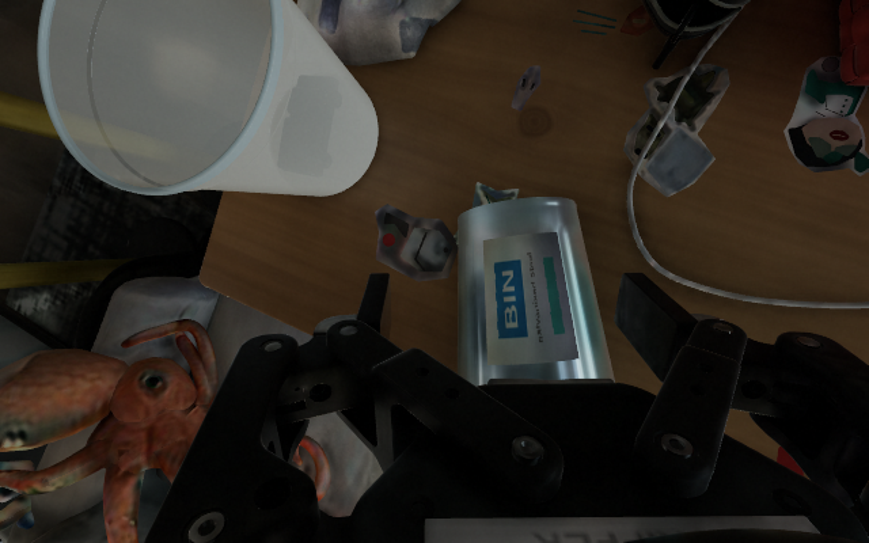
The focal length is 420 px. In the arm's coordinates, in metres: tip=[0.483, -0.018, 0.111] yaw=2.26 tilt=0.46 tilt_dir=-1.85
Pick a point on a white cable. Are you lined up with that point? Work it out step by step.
White cable: at (682, 280)
Going straight down, the gripper lands at: (503, 276)
Error right in the picture ≈ 0.092 m
Error up in the picture ≈ -0.003 m
Picture right, in the arm's axes = (cos(yaw), sin(yaw)) = (cos(2.26), sin(2.26)) = (-0.636, 0.772)
Picture up, in the arm's axes = (-sin(yaw), cos(yaw)) = (-0.772, -0.636)
Move = error right × picture right + error up × picture up = 0.092 × (-0.636, 0.772) + (-0.003) × (-0.772, -0.636) = (-0.056, 0.073) m
Goal = tip + move = (0.483, -0.018) + (-0.056, 0.073) = (0.427, 0.055) m
Length of the move = √((-0.056)² + 0.073²) = 0.092 m
Lined up (within 0.02 m)? 0.092 ≥ 0.02, so no
